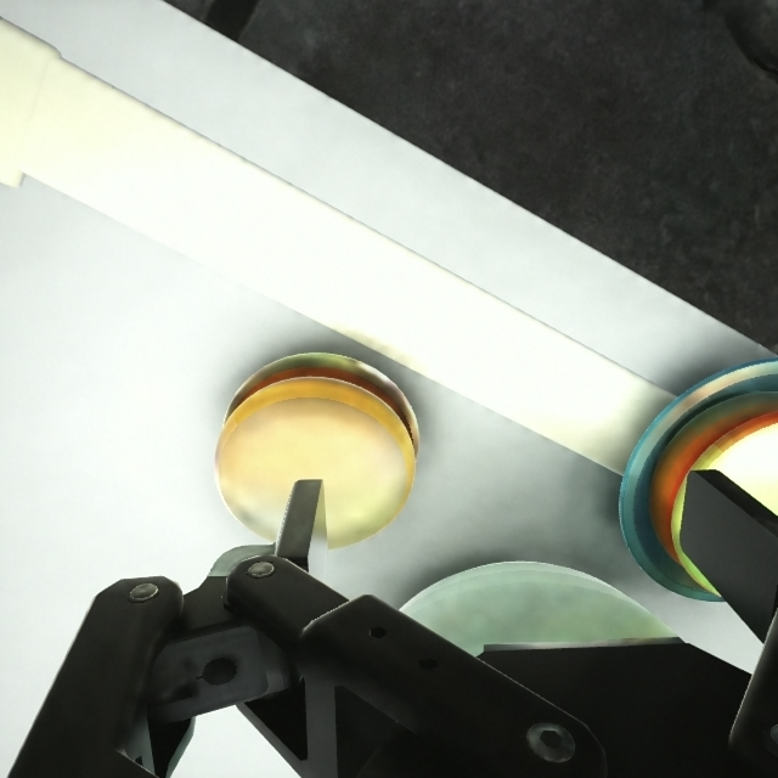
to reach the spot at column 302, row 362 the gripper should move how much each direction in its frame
left by 5.5 centimetres, up by 2.1 centimetres, forward by 5.4 centimetres
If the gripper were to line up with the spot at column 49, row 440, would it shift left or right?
left
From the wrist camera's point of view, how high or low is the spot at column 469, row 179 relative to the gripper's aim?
up by 7.9 centimetres
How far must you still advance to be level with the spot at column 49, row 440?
7.0 centimetres
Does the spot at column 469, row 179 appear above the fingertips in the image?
yes
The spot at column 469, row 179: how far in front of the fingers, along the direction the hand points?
6.0 centimetres
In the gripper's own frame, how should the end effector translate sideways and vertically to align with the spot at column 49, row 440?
left by 14.9 centimetres, down by 1.1 centimetres
